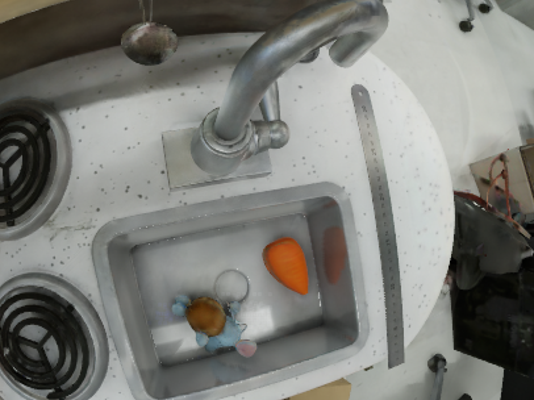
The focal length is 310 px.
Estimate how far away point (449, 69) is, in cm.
109.6
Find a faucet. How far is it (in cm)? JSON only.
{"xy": [322, 28], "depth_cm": 10.2}
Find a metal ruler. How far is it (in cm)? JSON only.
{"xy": [378, 161], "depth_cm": 32.1}
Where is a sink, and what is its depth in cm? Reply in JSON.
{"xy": [150, 280], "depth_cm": 32.3}
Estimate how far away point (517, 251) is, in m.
0.739
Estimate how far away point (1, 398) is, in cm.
21.5
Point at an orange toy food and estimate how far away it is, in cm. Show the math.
Location: (288, 266)
Endpoints: (277, 239), (294, 291)
Span in pixels = sqrt((294 - 277)**2 + (291 - 239)**2) = 55 px
Real span ~ 6.5 cm
Distance = focal length * real span / span in pixels = 310 * 6.5 / 55 = 36.6 cm
